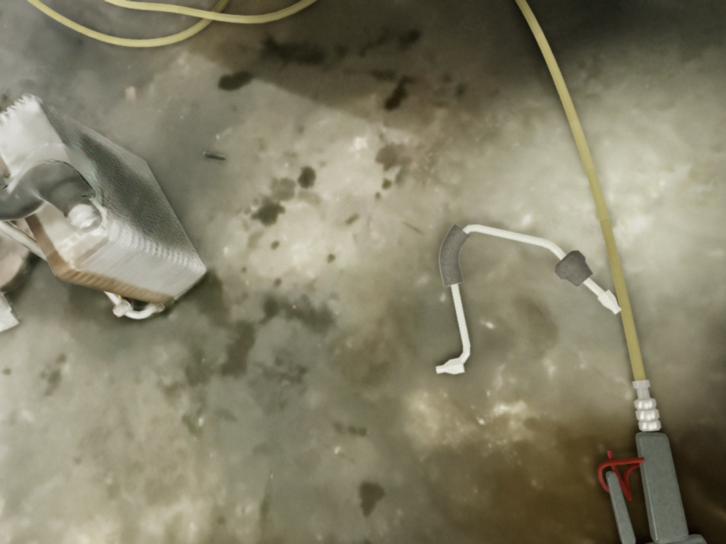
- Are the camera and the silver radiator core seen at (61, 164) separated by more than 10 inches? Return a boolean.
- True
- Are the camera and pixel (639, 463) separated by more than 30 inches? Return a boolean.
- False
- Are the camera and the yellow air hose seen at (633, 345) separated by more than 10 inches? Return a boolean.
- True
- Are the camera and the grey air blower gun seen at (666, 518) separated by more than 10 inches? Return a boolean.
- True
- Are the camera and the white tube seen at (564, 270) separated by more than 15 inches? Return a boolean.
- True
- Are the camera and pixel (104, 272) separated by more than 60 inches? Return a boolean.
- False
